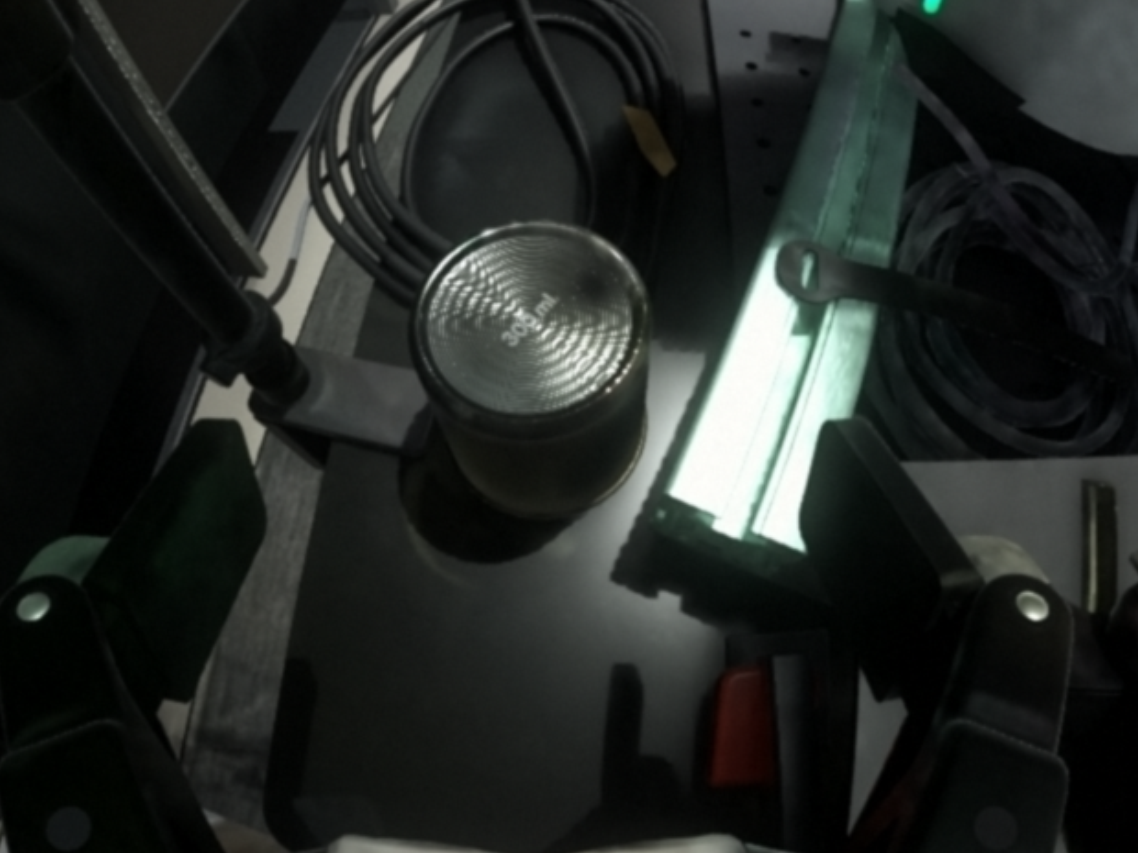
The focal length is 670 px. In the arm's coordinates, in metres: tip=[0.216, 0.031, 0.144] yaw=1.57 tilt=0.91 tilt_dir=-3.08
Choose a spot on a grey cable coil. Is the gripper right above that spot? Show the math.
Grey cable coil: at (938, 224)
Where the gripper would land: (556, 541)
Offset right in the picture ≈ 0.136 m
Offset up in the picture ≈ 0.090 m
Picture right, in the arm's axes = (cos(yaw), sin(yaw)) = (cos(1.57), sin(1.57)) = (0.001, 1.000)
Picture up, in the arm's axes = (-sin(yaw), cos(yaw)) = (-1.000, 0.001)
Move = offset right · picture right + offset up · picture up = 0.136 · (0.001, 1.000) + 0.090 · (-1.000, 0.001) = (-0.090, 0.136) m
New position = tip + move = (0.216, 0.031) + (-0.090, 0.136) = (0.126, 0.167) m
Length of the move = √((-0.090)² + 0.136²) = 0.163 m
Lined up (within 0.02 m)? 0.163 ≥ 0.02, so no
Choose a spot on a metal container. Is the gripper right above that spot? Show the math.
Metal container: at (573, 408)
Where the gripper would land: (556, 541)
Offset right in the picture ≈ 0.007 m
Offset up in the picture ≈ 0.016 m
Picture right, in the arm's axes = (cos(yaw), sin(yaw)) = (cos(1.57), sin(1.57)) = (0.001, 1.000)
Picture up, in the arm's axes = (-sin(yaw), cos(yaw)) = (-1.000, 0.001)
Move = offset right · picture right + offset up · picture up = 0.007 · (0.001, 1.000) + 0.016 · (-1.000, 0.001) = (-0.016, 0.007) m
New position = tip + move = (0.216, 0.031) + (-0.016, 0.007) = (0.200, 0.038) m
Length of the move = √((-0.016)² + 0.007²) = 0.017 m
Lined up (within 0.02 m)? 0.017 < 0.02, so yes
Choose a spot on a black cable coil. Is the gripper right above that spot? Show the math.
Black cable coil: at (628, 19)
Where the gripper would land: (556, 541)
Offset right in the picture ≈ 0.042 m
Offset up in the picture ≈ 0.243 m
Picture right, in the arm's axes = (cos(yaw), sin(yaw)) = (cos(1.57), sin(1.57)) = (0.001, 1.000)
Picture up, in the arm's axes = (-sin(yaw), cos(yaw)) = (-1.000, 0.001)
Move = offset right · picture right + offset up · picture up = 0.042 · (0.001, 1.000) + 0.243 · (-1.000, 0.001) = (-0.243, 0.042) m
New position = tip + move = (0.216, 0.031) + (-0.243, 0.042) = (-0.027, 0.073) m
Length of the move = √((-0.243)² + 0.042²) = 0.247 m
Lined up (within 0.02 m)? 0.247 ≥ 0.02, so no
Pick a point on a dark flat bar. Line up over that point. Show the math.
Dark flat bar: at (1019, 323)
Where the gripper would land: (556, 541)
Offset right in the picture ≈ 0.147 m
Offset up in the picture ≈ 0.045 m
Picture right, in the arm's axes = (cos(yaw), sin(yaw)) = (cos(1.57), sin(1.57)) = (0.001, 1.000)
Picture up, in the arm's axes = (-sin(yaw), cos(yaw)) = (-1.000, 0.001)
Move = offset right · picture right + offset up · picture up = 0.147 · (0.001, 1.000) + 0.045 · (-1.000, 0.001) = (-0.045, 0.147) m
New position = tip + move = (0.216, 0.031) + (-0.045, 0.147) = (0.171, 0.178) m
Length of the move = √((-0.045)² + 0.147²) = 0.154 m
Lined up to begin with (within 0.02 m)? 0.154 ≥ 0.02, so no
